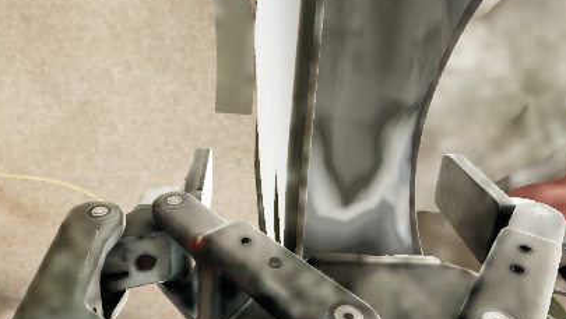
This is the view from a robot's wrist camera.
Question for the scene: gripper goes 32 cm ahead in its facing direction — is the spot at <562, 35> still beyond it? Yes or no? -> no
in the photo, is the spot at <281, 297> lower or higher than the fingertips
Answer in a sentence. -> In the photo, the spot at <281, 297> appears lower than the fingertips.
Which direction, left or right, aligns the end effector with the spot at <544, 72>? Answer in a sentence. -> Measured against the claw, the spot at <544, 72> lies right.
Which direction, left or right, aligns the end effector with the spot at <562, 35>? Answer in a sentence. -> The lateral correction needed for the spot at <562, 35> is to the right.
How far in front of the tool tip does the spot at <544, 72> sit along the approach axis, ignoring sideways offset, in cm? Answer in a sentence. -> The forward distance from the fingertips along the gripper's pointing direction to the spot at <544, 72> is 12.5 cm.
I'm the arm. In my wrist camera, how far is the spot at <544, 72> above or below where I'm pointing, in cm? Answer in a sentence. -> On the wrist cam picture, the spot at <544, 72> is away from where the fingers aim, vertically, by 0.7 cm up.
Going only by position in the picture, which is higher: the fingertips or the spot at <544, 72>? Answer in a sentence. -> In the picture, the spot at <544, 72> appears higher than the fingertips.
